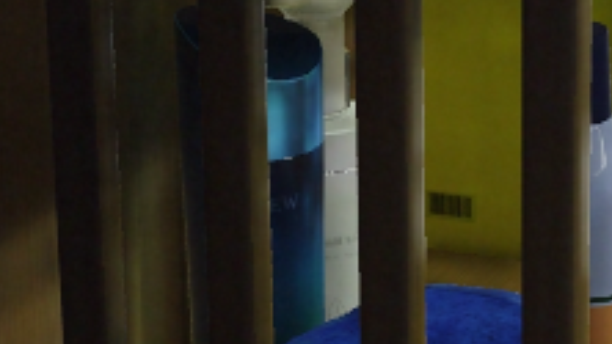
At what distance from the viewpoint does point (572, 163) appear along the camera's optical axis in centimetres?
82.7

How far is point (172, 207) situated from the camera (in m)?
1.179

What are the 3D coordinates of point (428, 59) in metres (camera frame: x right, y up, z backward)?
(0.054, 0.050, -1.340)

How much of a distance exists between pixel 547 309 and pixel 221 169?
0.343ft

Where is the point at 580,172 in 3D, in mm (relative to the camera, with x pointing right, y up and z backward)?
(75, 0, -829)

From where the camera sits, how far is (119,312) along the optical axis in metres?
0.916

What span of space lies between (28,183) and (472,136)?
0.319m

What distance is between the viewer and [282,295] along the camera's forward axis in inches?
43.06

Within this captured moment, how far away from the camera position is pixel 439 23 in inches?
52.44

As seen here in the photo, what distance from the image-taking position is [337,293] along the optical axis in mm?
1149

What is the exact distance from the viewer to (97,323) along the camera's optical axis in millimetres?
912

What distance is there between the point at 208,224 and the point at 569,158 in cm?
11.7

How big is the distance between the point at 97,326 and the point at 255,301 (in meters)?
0.055

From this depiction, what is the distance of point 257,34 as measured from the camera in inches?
33.97

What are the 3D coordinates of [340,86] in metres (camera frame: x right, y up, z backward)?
(0.013, 0.032, -1.139)

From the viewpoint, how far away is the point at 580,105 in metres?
0.823
